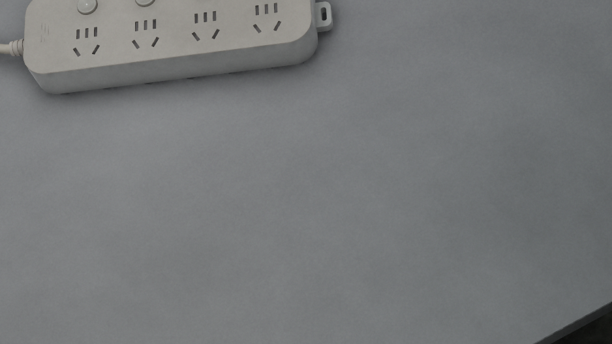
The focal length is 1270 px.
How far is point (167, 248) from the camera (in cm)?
83.0
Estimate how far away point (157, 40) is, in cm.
86.7
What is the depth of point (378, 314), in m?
0.78
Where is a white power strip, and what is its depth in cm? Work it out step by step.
Pixel: (196, 30)
Opposite edges: (9, 50), (330, 5)
Apparent size = √((330 - 9)² + (50 - 5)²) = 324 px
Actual size ≈ 22.8 cm
Depth = focal length · actual size / apparent size = 1270 · 22.8 / 324 = 89.4 cm
